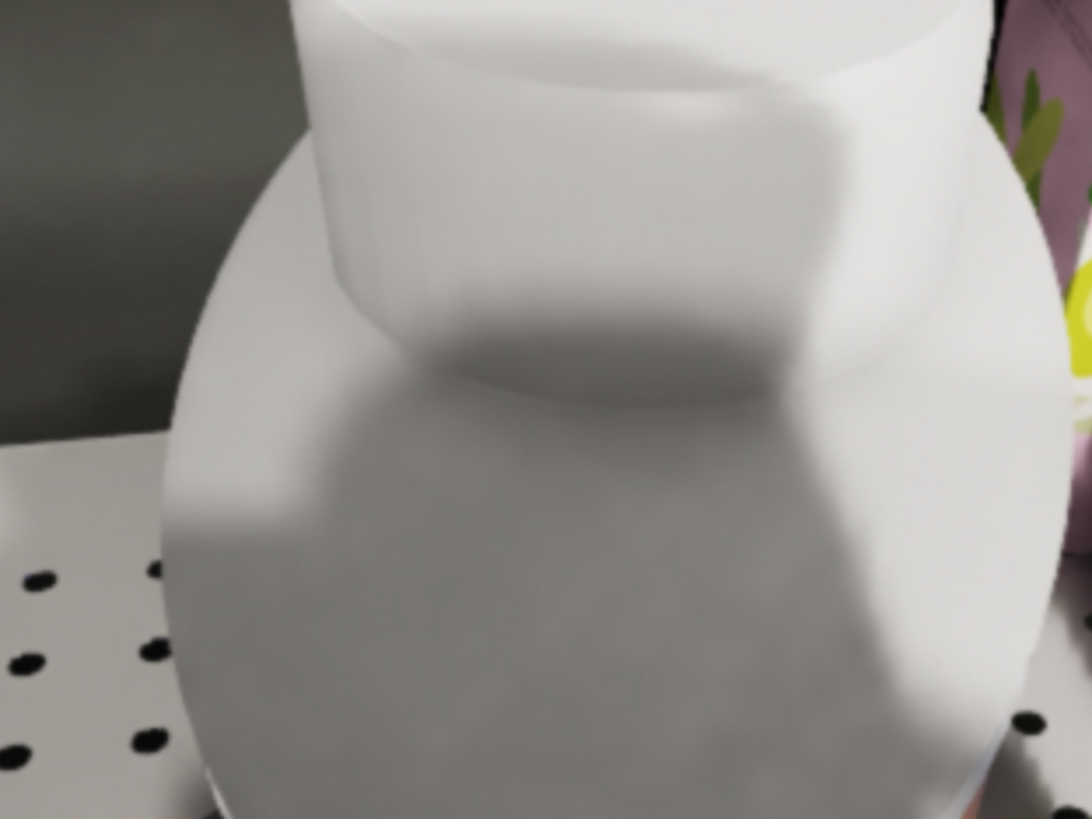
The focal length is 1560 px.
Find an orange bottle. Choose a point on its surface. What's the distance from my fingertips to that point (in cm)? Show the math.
Where the fingertips would meet: at (695, 784), depth ≈ 13.9 cm
Orange bottle: at (491, 537), depth ≈ 7.5 cm
Forward = object depth - fingertip depth = 7.5 - 13.9 = -6.4 cm
Right of the fingertips ≈ -0.8 cm
Down from the fingertips ≈ -1.9 cm
Straight-line distance = √(forward² + right² + down²) = √((-6.4)² + (-0.8)² + (-1.9)²) = 6.7 cm
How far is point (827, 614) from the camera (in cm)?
7.2
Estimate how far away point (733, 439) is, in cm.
8.1
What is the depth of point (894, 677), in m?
0.07
